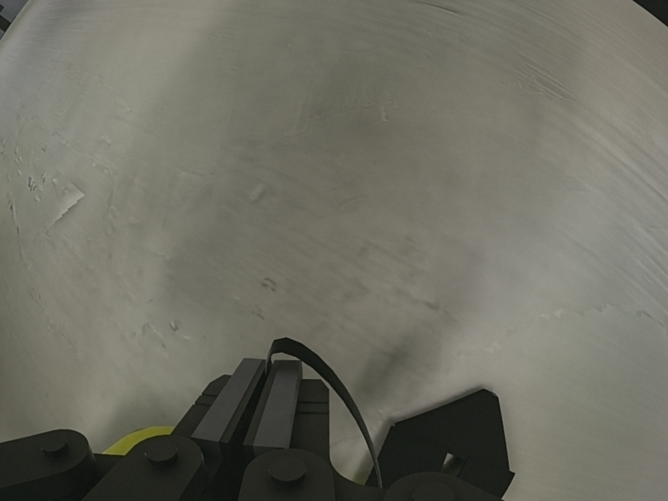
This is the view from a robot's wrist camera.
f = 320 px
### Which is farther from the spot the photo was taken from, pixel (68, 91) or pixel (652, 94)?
Pixel (68, 91)

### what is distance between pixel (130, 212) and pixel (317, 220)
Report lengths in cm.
About 10.0 centimetres

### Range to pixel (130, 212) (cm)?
About 14.2 centimetres

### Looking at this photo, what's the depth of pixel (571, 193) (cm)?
About 10.9 centimetres

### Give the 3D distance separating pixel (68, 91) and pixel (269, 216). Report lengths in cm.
About 22.6 centimetres

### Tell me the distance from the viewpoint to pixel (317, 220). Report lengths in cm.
About 12.5 centimetres

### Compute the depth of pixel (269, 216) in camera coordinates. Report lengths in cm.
About 12.9 centimetres

